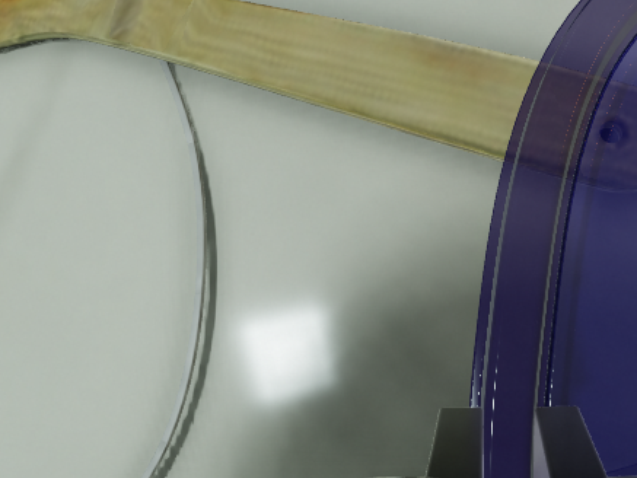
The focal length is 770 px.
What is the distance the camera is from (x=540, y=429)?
0.356 ft

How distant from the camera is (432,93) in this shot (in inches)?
7.76

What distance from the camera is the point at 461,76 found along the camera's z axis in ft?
0.642

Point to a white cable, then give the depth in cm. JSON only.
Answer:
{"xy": [188, 369], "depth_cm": 21.2}

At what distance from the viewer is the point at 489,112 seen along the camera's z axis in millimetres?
193
